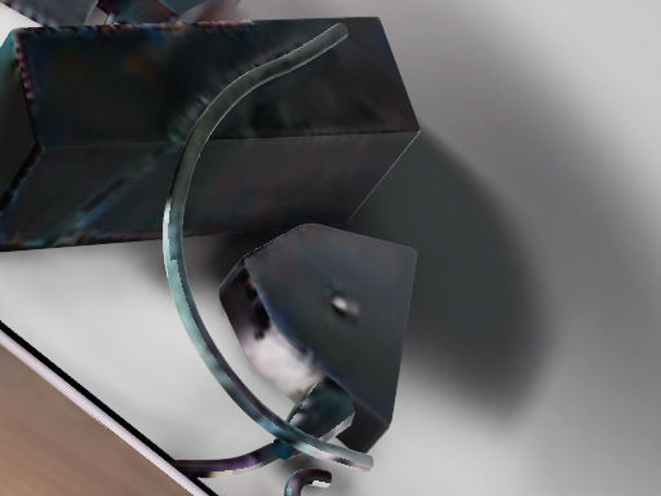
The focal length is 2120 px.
> i need the depth for the point at column 31, row 187
(in cm) Reply in plain English.
The camera sees the point at column 31, row 187 at a depth of 71.2 cm.
> Camera-to-dark adapter at column 316, row 306 range? (in cm) Reply in plain English.
The distance between the lens and the dark adapter at column 316, row 306 is 77.3 cm.
> What depth would a depth sensor at the camera report for the point at column 344, row 120? (in cm) Reply in plain English.
Seen from the camera, the point at column 344, row 120 lies at a depth of 79.2 cm.
